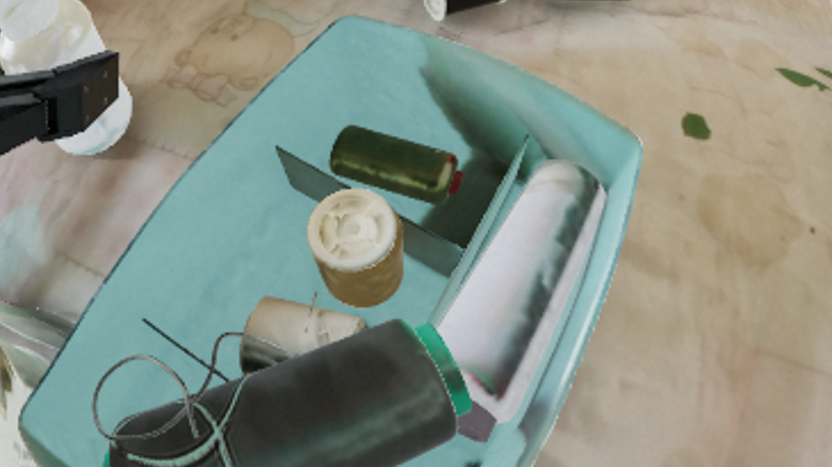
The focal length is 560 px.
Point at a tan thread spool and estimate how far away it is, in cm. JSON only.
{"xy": [343, 249], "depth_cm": 20.8}
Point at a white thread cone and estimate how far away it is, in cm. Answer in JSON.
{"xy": [532, 285], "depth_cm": 19.8}
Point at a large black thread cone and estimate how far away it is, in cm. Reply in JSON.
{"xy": [297, 456], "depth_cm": 13.9}
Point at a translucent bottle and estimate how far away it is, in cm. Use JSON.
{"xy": [26, 37], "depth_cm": 22.7}
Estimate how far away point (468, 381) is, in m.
0.18
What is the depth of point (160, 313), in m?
0.22
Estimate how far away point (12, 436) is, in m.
0.16
